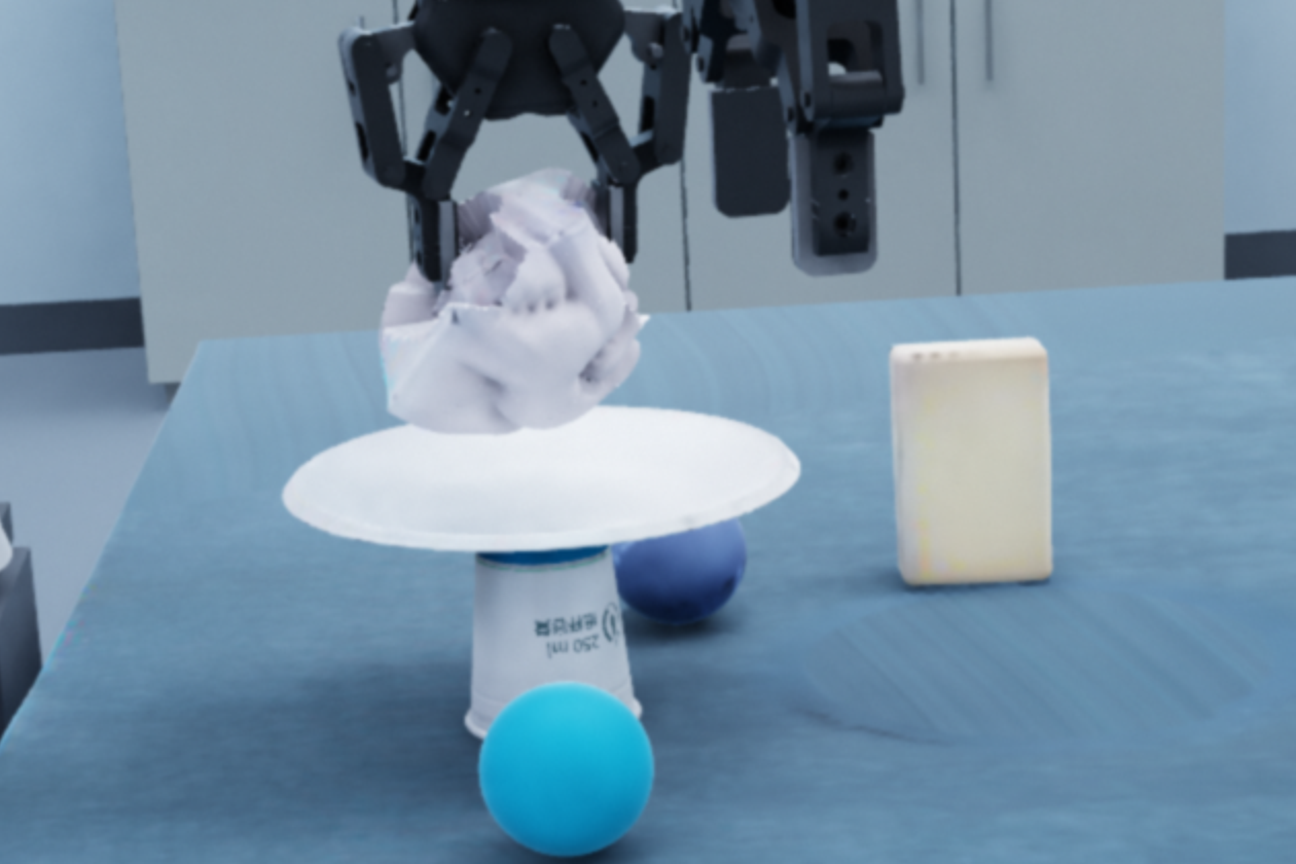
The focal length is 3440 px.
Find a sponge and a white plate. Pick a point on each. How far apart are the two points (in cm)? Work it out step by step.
Sponge: at (976, 391), depth ≈ 152.6 cm
White plate: at (389, 472), depth ≈ 141.3 cm
Gap across the image ≈ 25.4 cm
Depth gap = 152.6 − 141.3 = 11.3 cm
Straight-line distance = √(gap across the image² + depth gap²) = √(25.4² + 11.3²) = 27.8 cm
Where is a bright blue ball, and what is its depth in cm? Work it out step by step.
Location: (597, 776)
Opposite edges: (479, 768), (653, 768)
Apparent size = 653 − 479 = 174 px
Physical size ≈ 6.3 cm
Distance = focal length × physical size ÷ apparent size = 3440 × 6.3 ÷ 174 = 124.6 cm
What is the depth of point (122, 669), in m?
1.491
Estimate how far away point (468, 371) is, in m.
1.314
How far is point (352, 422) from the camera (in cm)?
189.9
